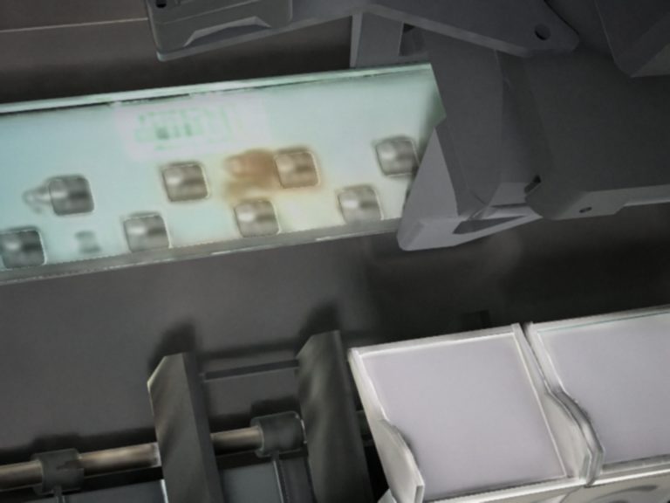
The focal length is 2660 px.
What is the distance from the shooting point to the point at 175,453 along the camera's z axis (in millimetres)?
576

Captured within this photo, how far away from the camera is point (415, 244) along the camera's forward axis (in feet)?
1.895

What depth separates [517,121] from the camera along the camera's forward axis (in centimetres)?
50.2

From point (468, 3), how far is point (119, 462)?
0.505ft

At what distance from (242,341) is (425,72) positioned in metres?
0.085

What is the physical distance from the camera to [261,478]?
598 millimetres

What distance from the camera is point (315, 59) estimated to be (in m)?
0.651

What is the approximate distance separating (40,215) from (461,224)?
0.302 feet

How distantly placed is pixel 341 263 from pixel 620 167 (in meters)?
0.170

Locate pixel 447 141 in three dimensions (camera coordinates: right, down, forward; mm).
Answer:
(22, -21, 512)

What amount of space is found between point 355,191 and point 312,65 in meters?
0.079

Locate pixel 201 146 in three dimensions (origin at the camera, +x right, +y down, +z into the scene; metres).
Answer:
(-0.029, -0.023, 0.571)

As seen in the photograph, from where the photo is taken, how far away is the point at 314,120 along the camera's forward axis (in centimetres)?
58.4

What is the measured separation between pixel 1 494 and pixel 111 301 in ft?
0.172

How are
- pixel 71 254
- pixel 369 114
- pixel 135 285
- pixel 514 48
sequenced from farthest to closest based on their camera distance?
1. pixel 135 285
2. pixel 369 114
3. pixel 71 254
4. pixel 514 48

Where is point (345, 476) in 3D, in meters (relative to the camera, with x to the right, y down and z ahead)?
(0.002, 0.049, 0.582)

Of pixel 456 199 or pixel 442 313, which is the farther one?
pixel 442 313

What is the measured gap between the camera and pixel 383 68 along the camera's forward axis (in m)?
0.589

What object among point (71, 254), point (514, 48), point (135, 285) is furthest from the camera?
point (135, 285)

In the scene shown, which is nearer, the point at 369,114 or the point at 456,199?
the point at 456,199

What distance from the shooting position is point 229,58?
642 mm

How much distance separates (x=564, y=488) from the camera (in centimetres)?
48.5
